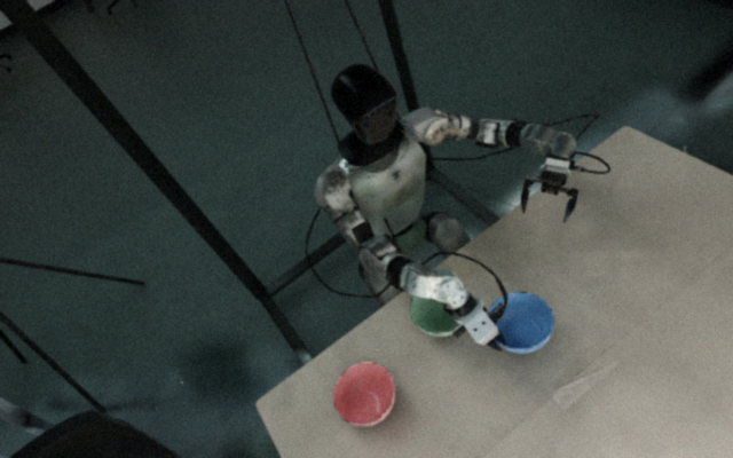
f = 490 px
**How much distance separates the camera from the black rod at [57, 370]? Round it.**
205 cm

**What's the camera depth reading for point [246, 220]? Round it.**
271 cm

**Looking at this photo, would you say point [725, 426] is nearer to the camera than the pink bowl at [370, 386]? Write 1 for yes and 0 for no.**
1

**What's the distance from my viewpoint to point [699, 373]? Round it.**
90 cm

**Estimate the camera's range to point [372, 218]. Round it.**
118 cm

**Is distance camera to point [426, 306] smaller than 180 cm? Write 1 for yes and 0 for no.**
1

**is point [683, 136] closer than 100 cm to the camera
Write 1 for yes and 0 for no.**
0

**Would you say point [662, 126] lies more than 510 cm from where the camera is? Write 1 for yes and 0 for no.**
0

